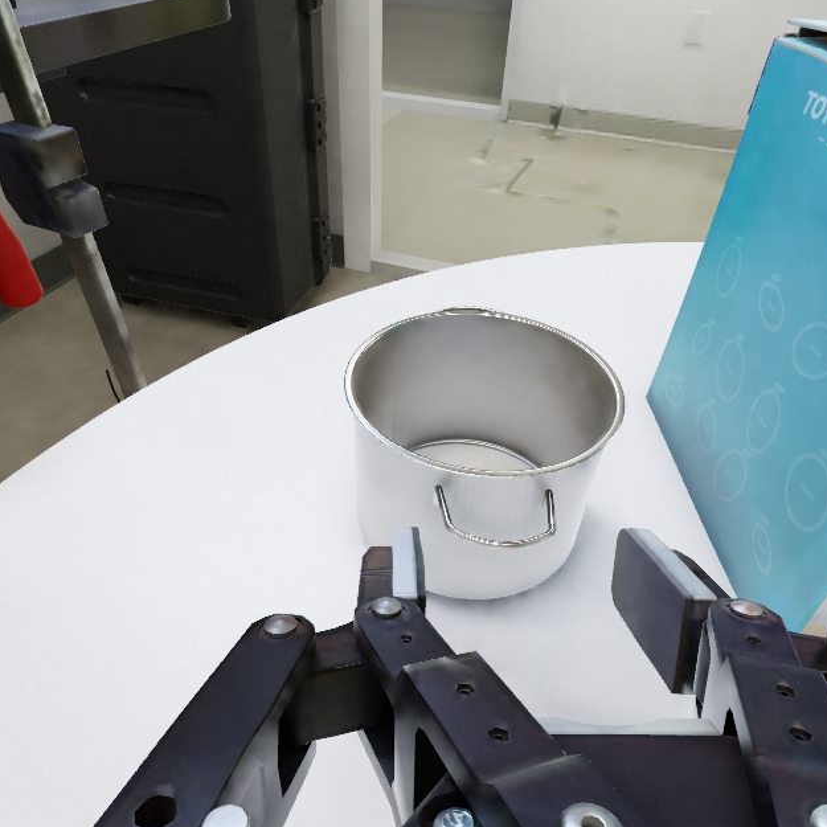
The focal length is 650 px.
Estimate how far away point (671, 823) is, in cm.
7.6
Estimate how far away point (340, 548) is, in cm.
25.4
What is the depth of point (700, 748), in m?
0.088
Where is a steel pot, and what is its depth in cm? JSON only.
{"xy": [446, 389], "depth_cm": 28.4}
